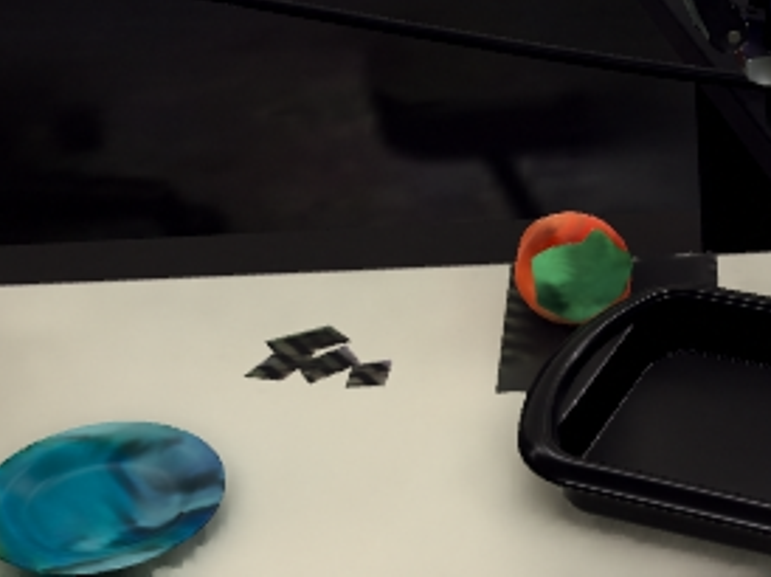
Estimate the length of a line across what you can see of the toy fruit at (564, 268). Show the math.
True span ≈ 5.2 cm
Edges: (520, 291), (621, 241)
Span in the image = √((621 - 520)² + (291 - 241)²) = 113 px
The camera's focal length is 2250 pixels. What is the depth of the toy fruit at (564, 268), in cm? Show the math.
Depth = focal length × true span / span in the image = 2250 × 5.2 / 113 = 103.5 cm
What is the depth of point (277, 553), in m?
0.910
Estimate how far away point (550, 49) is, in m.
1.259
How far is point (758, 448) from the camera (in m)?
0.942
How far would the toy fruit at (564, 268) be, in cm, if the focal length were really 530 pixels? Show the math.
Depth = focal length × true span / span in the image = 530 × 5.2 / 113 = 24.4 cm
